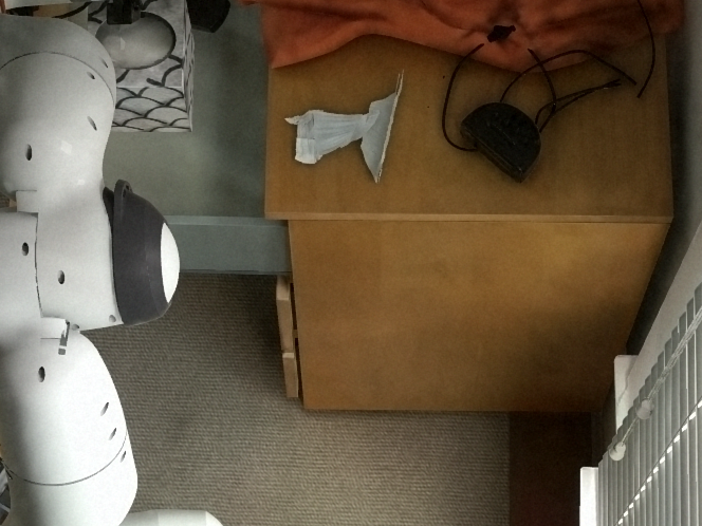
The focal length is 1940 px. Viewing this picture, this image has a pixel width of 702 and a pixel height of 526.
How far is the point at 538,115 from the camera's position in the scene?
230.8 cm

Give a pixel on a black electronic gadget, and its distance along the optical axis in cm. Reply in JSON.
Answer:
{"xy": [511, 142], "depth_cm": 227.1}

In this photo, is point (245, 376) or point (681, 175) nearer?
point (681, 175)

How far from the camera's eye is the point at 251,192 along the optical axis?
2.550 metres

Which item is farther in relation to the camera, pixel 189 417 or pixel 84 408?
pixel 189 417

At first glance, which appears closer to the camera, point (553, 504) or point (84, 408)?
point (84, 408)

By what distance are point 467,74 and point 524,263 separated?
0.253 metres

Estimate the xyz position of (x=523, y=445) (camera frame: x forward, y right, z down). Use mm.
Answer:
(2989, 266, 281)

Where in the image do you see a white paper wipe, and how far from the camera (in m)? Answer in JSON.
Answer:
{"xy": [380, 117], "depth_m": 2.317}

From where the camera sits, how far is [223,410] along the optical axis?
2.987m

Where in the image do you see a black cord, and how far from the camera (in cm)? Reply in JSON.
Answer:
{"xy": [547, 75], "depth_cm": 231.6}

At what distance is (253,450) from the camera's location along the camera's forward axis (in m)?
2.966

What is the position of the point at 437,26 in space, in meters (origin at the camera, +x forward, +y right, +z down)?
(2.332, 0.104, -0.284)

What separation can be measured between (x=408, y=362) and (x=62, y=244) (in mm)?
1233

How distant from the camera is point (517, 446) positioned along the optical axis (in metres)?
2.988

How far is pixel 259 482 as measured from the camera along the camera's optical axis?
2949 mm

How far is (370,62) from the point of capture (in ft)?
7.743

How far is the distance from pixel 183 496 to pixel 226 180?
608 mm

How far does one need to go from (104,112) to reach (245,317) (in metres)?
1.397

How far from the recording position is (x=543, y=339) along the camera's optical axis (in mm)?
2685
